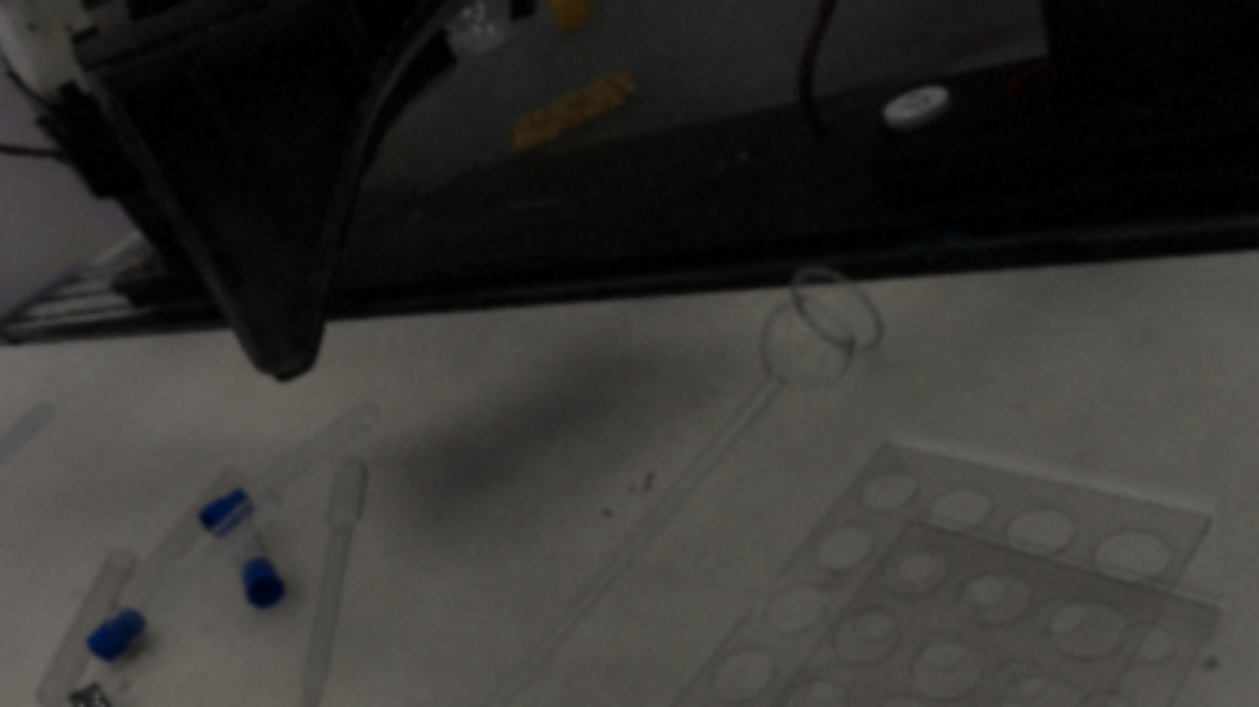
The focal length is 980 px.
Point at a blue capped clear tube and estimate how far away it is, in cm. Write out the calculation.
Position in the image: (153, 595)
Opposite edges: (113, 638), (276, 492)
Size in the image = √((276 − 113)² + (638 − 492)²) = 219 px
True size ≈ 7.8 cm
Depth = focal length × true size ÷ size in the image = 980 × 7.8 ÷ 219 = 34.9 cm
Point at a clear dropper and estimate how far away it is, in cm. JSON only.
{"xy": [332, 574], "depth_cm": 33.4}
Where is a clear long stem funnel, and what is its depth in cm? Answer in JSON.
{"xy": [809, 323], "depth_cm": 29.8}
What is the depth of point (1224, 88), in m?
0.315
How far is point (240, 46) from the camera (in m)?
0.240
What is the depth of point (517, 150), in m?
0.640
